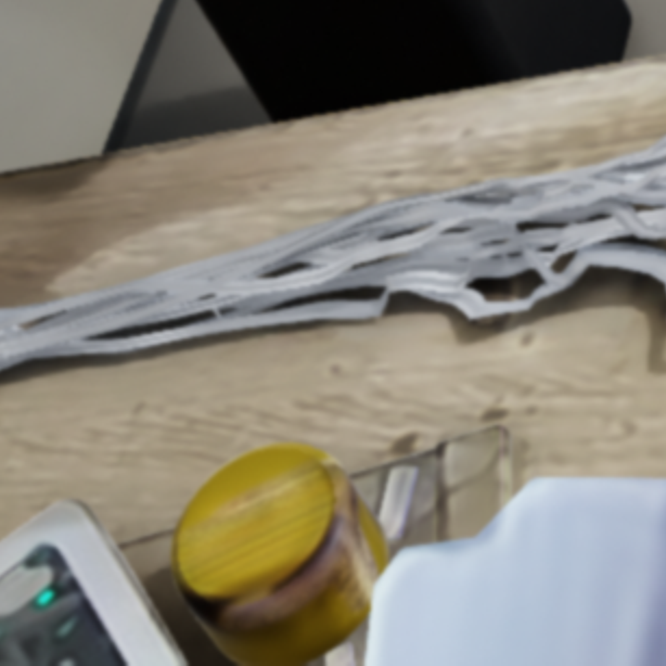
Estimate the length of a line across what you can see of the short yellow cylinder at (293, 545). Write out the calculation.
True size ≈ 5.3 cm
Endpoints: (193, 615), (363, 497)
Size in pixels = √((363 - 193)² + (615 - 497)²) = 207 px
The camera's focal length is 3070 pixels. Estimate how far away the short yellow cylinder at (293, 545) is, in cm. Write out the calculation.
Distance = focal length × true size / size in pixels = 3070 × 5.3 / 207 = 78.6 cm
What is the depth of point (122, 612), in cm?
81.3
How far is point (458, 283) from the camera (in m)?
0.872
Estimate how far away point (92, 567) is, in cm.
83.0
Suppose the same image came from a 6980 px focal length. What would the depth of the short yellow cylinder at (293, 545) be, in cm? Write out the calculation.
Distance = focal length × true size / size in pixels = 6980 × 5.3 / 207 = 178.7 cm
